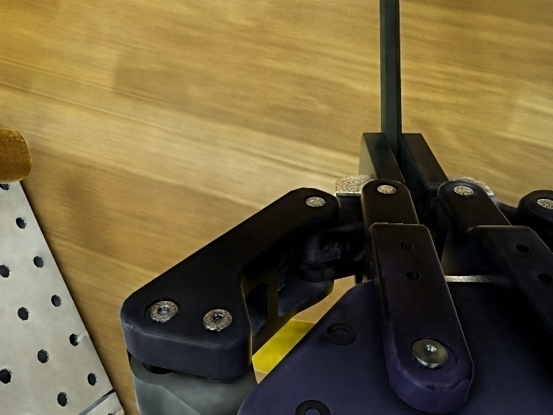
the surface at [52, 359] depth from viewpoint: 0.272 m
the surface at [20, 45] depth from viewpoint: 0.302 m
the surface at [410, 309] depth from viewpoint: 0.080 m
